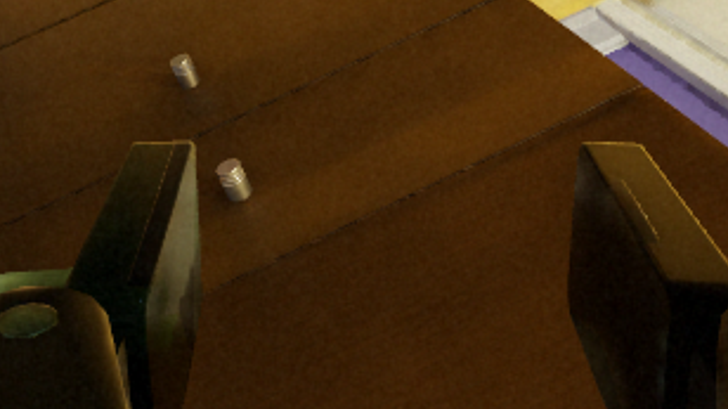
Estimate how far from the lens the spot at pixel 620,100 is.
A: 141 millimetres
B: 255 millimetres
C: 461 millimetres
D: 78 millimetres
-> C
Estimate how far from the lens the spot at pixel 594,74 is.
A: 851 millimetres
B: 481 millimetres
-> B
Estimate how far from the lens the spot at pixel 559,164 is.
A: 844 millimetres
B: 230 millimetres
C: 120 millimetres
D: 440 millimetres
-> D
Estimate how far from the lens the spot at pixel 74,3 is.
A: 747 millimetres
B: 406 millimetres
-> A
Estimate how far from the lens the spot at pixel 244,374 is.
A: 194 millimetres
B: 400 millimetres
-> B
